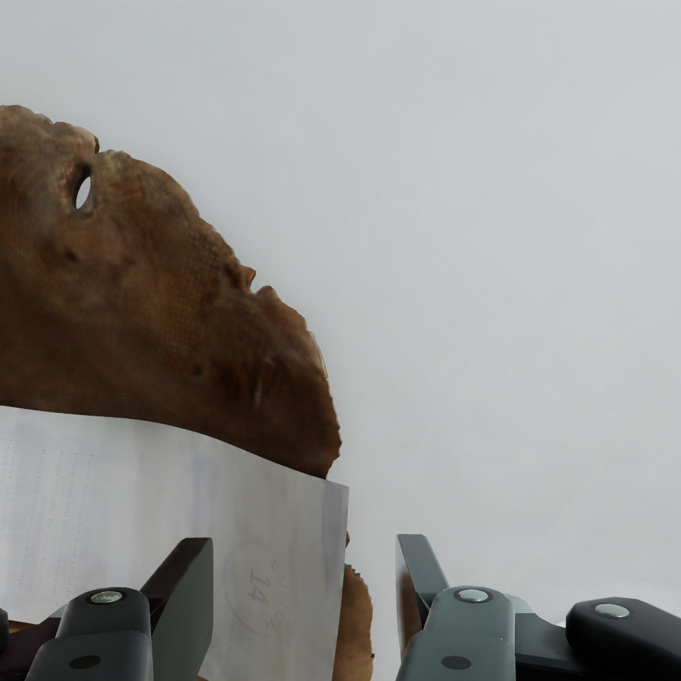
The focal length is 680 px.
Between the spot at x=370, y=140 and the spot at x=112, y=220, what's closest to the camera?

the spot at x=112, y=220

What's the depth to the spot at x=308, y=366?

19.2 centimeters

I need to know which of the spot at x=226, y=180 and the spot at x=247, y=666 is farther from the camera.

the spot at x=226, y=180

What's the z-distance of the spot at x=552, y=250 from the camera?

24.2 centimeters

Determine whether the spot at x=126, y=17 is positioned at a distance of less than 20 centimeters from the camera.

no

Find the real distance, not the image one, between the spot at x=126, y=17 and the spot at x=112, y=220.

10.3 centimeters

